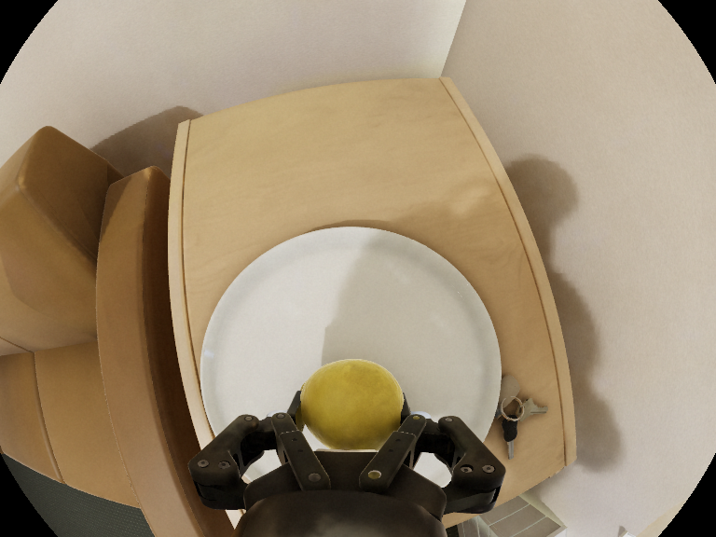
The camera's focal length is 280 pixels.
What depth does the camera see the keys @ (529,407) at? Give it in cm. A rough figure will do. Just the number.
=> 22
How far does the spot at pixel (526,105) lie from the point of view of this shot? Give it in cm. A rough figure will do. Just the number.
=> 31
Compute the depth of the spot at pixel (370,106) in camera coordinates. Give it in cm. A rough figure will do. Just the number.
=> 31
